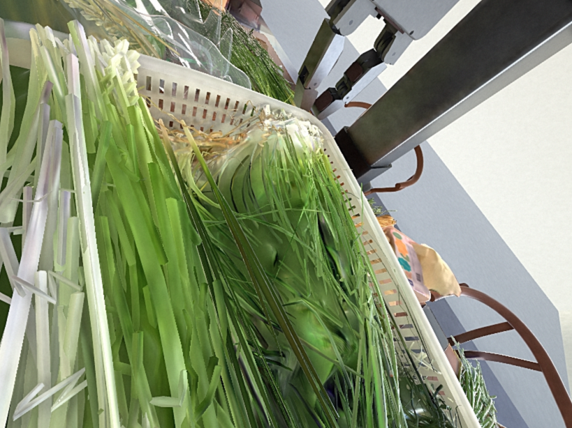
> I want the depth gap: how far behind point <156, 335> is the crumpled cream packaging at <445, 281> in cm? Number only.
29.6
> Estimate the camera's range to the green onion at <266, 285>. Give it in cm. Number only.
14.8
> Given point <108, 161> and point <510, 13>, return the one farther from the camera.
point <510, 13>
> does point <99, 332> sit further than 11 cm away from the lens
no
